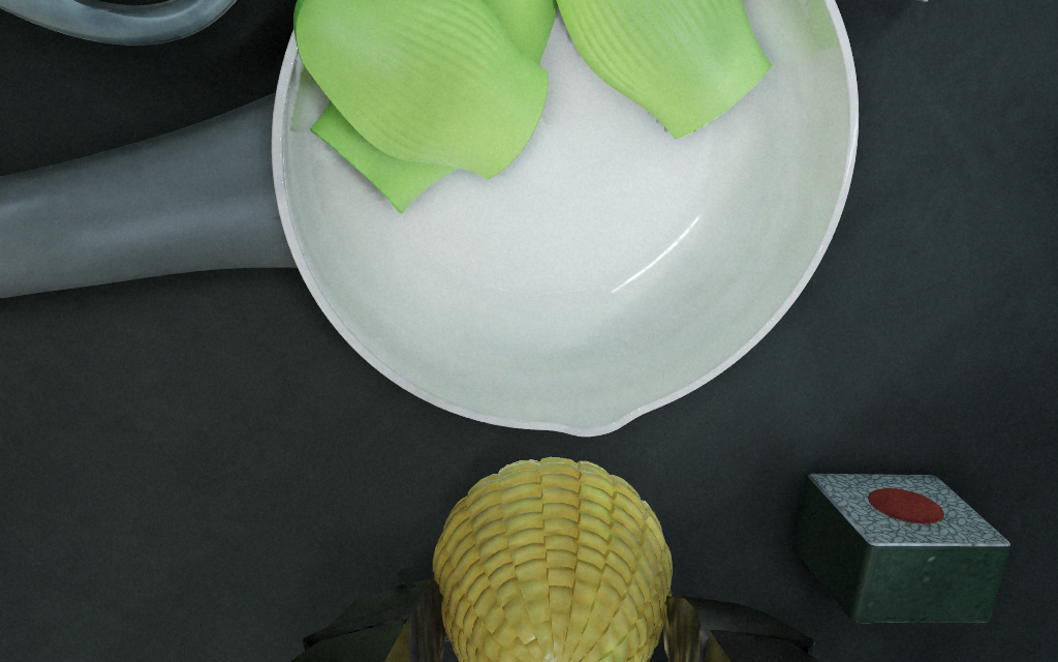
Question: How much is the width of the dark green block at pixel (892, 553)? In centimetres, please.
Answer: 5.2 centimetres

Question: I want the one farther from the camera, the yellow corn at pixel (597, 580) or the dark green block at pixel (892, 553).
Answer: the dark green block

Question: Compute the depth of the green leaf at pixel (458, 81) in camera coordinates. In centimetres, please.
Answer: 22.6 centimetres

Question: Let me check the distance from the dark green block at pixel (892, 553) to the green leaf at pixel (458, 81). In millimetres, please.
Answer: 145 millimetres

